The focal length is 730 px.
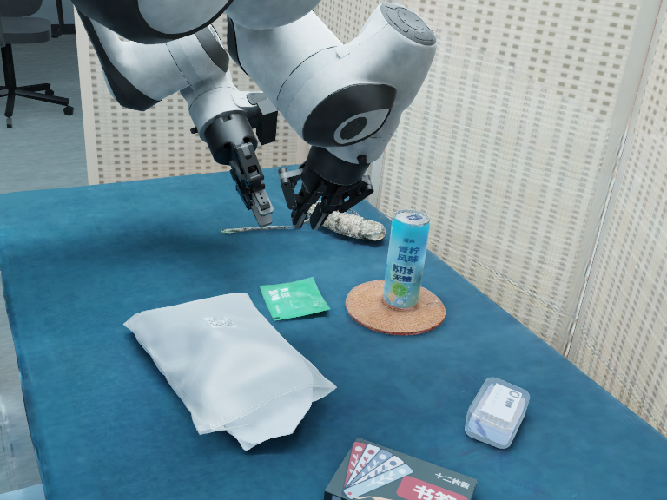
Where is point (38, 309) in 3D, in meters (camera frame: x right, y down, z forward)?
(-0.430, 0.087, 1.066)

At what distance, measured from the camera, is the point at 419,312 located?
1.12m

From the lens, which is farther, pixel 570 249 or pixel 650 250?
pixel 570 249

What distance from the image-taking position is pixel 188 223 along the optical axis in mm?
1358

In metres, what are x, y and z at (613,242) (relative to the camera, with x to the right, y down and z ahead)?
(0.468, -0.012, 1.220)

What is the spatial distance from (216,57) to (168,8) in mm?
771

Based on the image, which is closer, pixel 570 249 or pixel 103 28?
pixel 103 28

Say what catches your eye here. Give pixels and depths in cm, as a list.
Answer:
- round woven coaster (385, 318): 110.2 cm
- blue drink can (406, 228): 106.4 cm
- clear plastic case (496, 391): 91.7 cm
- white bag (216, 371): 87.4 cm
- green flat packet (289, 305): 111.5 cm

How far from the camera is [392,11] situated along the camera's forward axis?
29.44 inches

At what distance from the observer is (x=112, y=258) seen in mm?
1219

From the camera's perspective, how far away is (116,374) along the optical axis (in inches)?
37.23

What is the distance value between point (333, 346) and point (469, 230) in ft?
1.73

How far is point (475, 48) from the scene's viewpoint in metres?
1.32

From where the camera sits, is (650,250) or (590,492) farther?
(650,250)

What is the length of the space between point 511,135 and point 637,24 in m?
0.28

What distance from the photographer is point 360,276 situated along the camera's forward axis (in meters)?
1.23

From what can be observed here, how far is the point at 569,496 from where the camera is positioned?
0.81 metres

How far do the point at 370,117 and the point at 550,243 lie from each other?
0.73 meters
